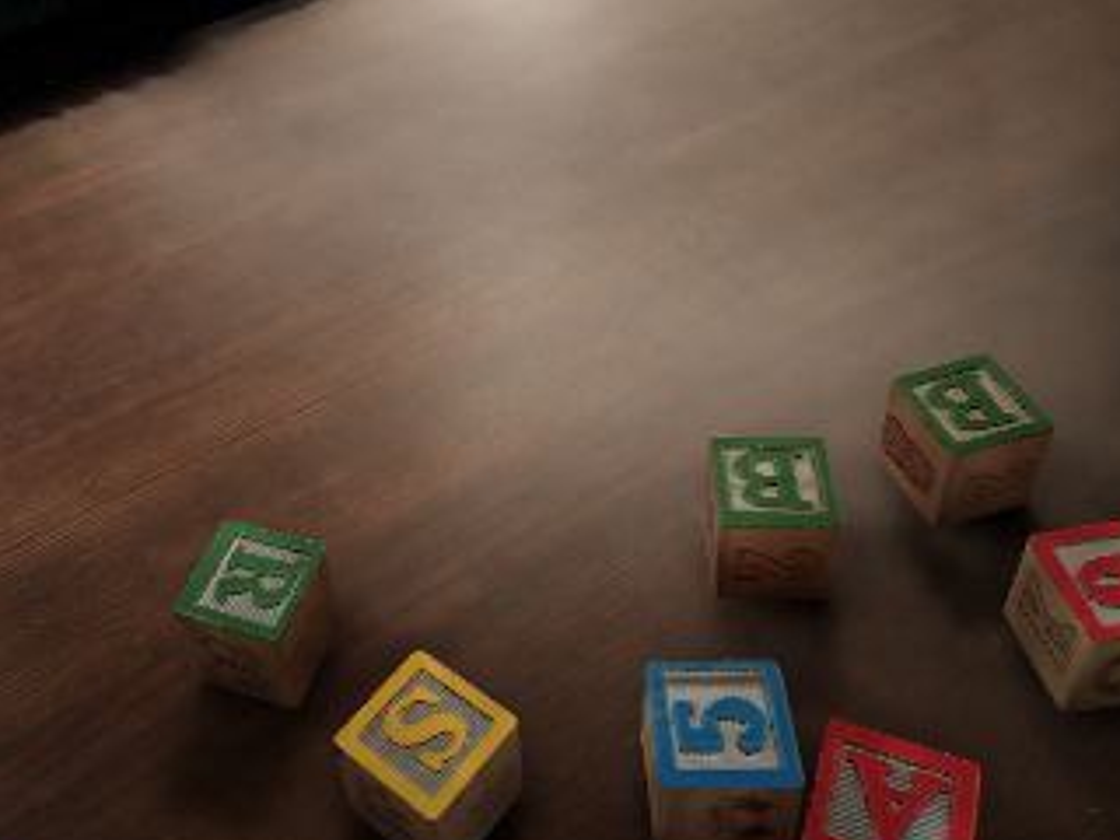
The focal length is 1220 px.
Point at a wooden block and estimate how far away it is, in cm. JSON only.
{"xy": [435, 810], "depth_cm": 25.6}
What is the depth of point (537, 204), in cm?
46.1
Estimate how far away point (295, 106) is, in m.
0.535
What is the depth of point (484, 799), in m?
0.271
